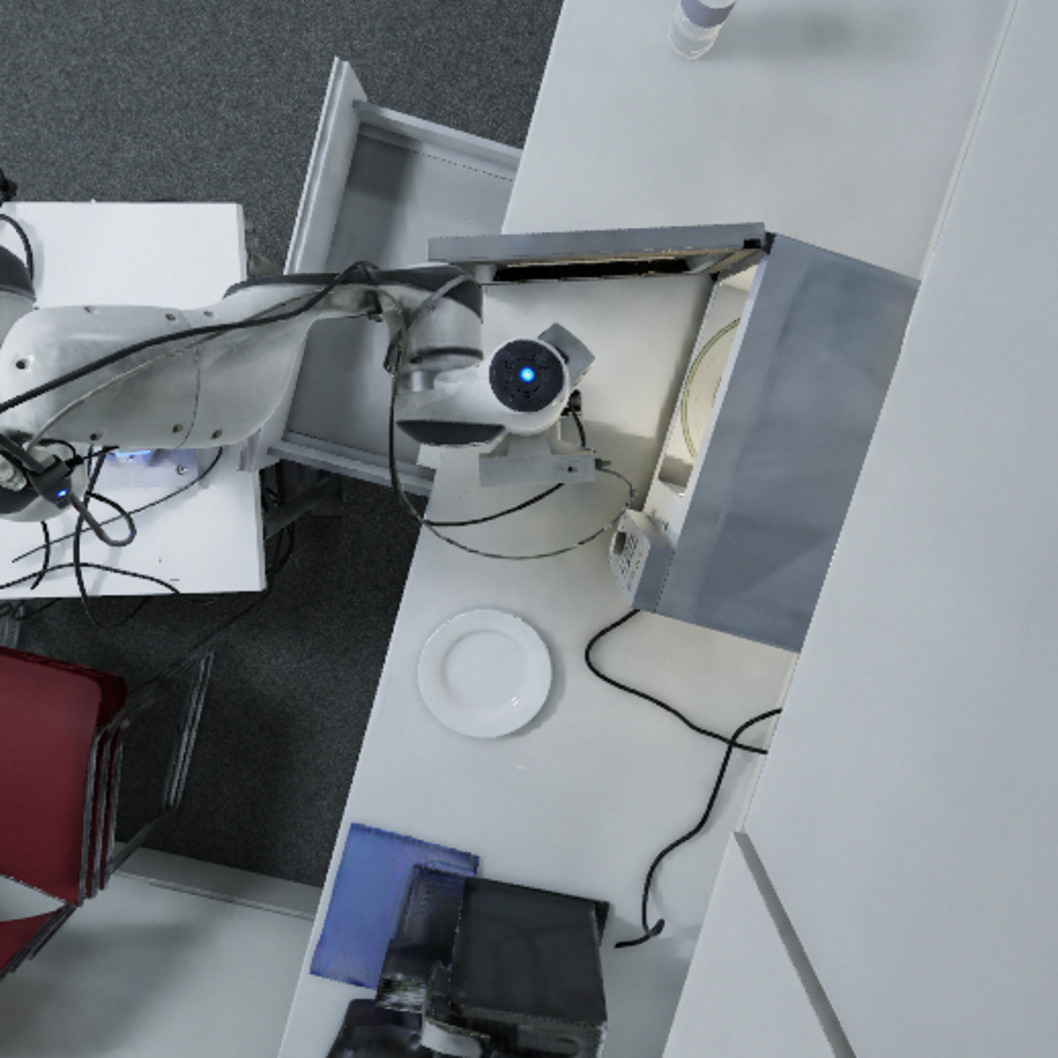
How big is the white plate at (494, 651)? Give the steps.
True size ≈ 18.8 cm
Edge pixels: (438, 720), (530, 628)
Apparent size = √((530 - 438)² + (720 - 628)²) = 130 px
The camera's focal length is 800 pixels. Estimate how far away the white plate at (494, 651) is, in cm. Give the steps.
Depth = focal length · true size / apparent size = 800 · 18.8 / 130 = 115.7 cm
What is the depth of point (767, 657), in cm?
117.4
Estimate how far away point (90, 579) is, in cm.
124.6
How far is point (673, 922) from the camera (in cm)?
122.0
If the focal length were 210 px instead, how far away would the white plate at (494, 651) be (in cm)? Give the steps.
Depth = focal length · true size / apparent size = 210 · 18.8 / 130 = 30.4 cm
